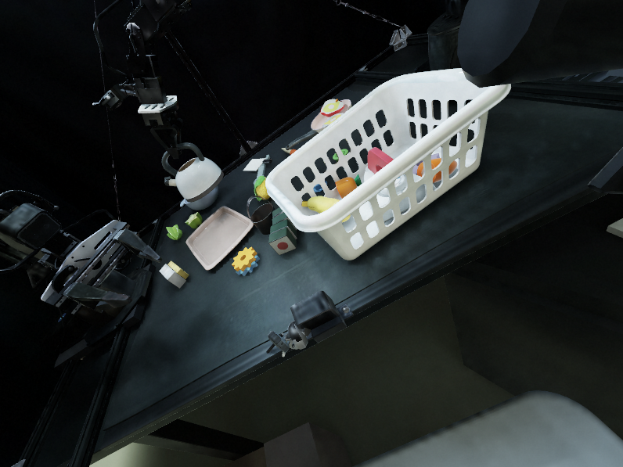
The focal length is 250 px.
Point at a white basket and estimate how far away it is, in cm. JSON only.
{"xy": [445, 88], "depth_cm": 32.0}
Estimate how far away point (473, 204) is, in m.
0.31
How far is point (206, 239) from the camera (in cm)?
64.8
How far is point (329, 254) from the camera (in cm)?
38.4
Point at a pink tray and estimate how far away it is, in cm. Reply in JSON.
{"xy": [227, 230], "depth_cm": 61.7}
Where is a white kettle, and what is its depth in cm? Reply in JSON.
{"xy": [194, 170], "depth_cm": 58.9}
